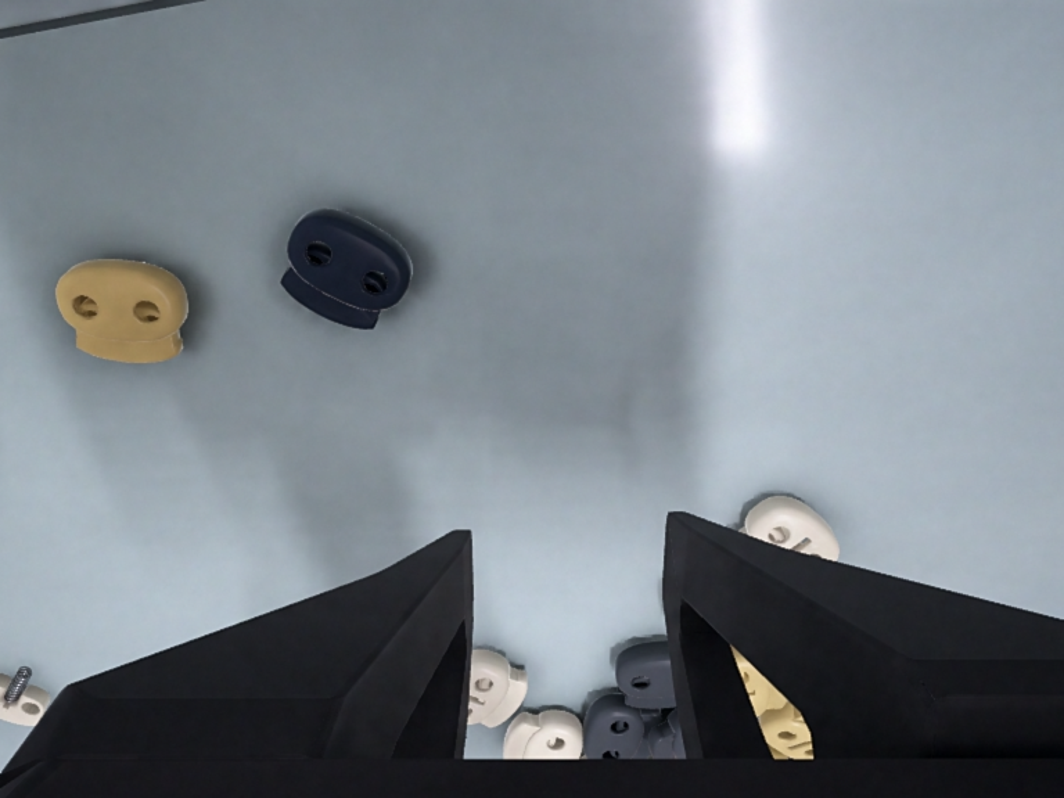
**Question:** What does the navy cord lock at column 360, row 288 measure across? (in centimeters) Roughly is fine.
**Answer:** 2

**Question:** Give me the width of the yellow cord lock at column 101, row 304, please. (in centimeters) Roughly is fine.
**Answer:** 2

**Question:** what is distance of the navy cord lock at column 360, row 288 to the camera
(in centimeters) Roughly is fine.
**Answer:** 14

